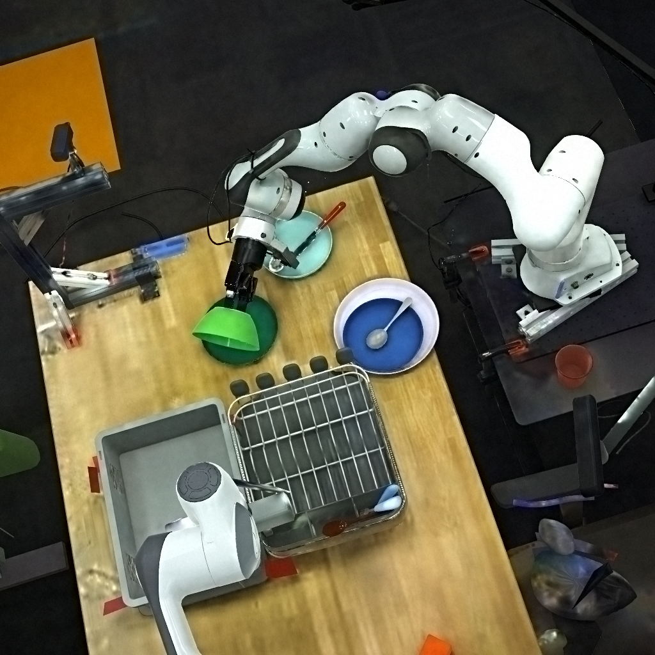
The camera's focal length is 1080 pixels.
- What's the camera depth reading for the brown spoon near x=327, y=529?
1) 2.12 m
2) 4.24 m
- 1
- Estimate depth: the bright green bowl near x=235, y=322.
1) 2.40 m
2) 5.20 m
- 1
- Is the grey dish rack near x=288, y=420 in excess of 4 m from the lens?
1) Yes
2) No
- 2
